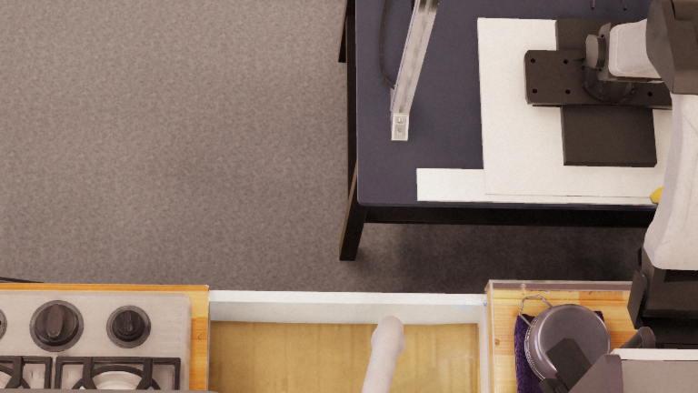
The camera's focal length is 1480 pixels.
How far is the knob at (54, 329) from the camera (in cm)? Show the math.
True span ≈ 4.7 cm
Opposite edges: (47, 344), (66, 306)
Span in the image = √((66 − 47)² + (344 − 306)²) = 42 px
Depth = focal length × true span / span in the image = 1480 × 4.7 / 42 = 165.6 cm
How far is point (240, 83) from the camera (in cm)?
234.8
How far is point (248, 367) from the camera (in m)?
1.740
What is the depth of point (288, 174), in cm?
229.9
